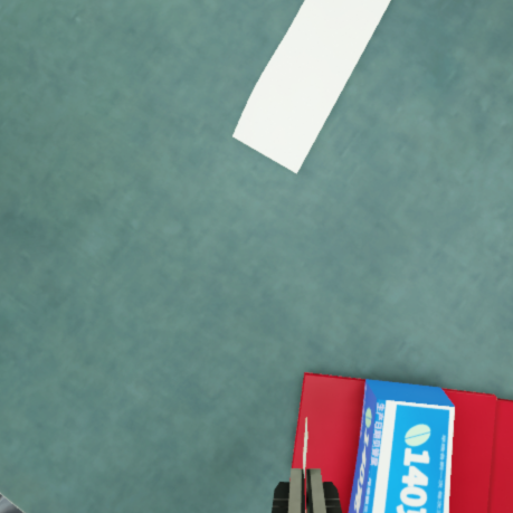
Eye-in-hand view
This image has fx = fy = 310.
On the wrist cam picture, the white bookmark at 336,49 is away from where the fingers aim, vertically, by 28.9 cm up.
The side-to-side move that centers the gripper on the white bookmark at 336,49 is 2.9 cm right.
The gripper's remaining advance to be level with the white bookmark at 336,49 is 10.1 cm.
